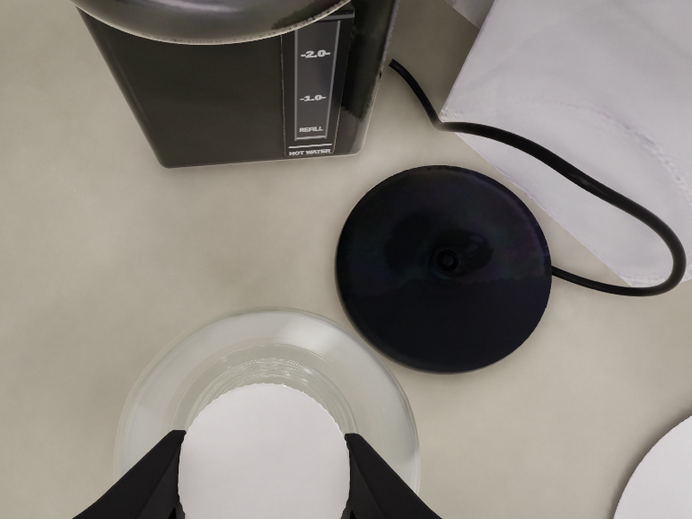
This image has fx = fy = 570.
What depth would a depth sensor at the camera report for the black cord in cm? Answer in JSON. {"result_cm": 27.6}
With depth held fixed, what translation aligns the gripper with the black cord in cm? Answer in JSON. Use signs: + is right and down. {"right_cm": 15.5, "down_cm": -0.4}
